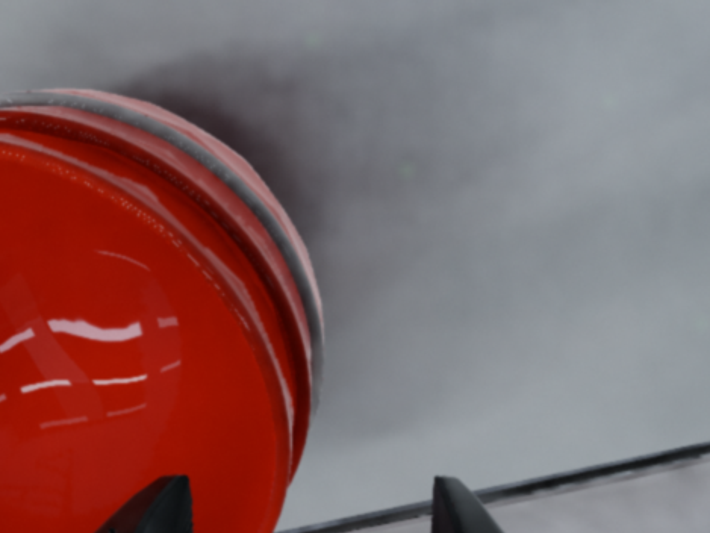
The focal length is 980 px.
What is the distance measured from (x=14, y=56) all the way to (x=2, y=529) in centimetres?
12.1

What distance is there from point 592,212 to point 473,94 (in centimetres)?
4.4

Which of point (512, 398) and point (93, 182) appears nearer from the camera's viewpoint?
point (93, 182)

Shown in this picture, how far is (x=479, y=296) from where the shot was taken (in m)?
0.27

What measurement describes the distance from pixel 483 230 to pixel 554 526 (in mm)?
95

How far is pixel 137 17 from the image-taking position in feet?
0.83

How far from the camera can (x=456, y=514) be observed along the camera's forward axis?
4.82 inches

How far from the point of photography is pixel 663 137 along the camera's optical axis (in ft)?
0.81

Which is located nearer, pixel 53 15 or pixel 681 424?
pixel 53 15

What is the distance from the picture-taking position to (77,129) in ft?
0.60

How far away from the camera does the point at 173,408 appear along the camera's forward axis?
0.785 ft

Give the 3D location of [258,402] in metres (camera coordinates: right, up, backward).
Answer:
(-0.021, -0.030, -0.217)

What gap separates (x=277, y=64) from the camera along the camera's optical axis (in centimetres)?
25.2

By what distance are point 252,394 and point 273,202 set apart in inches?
1.71

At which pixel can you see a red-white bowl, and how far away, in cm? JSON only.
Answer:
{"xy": [177, 127], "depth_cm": 20.2}

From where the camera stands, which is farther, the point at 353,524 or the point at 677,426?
the point at 353,524

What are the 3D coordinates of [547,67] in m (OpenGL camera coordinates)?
(0.048, 0.049, -0.243)

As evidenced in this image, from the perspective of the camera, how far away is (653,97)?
243mm
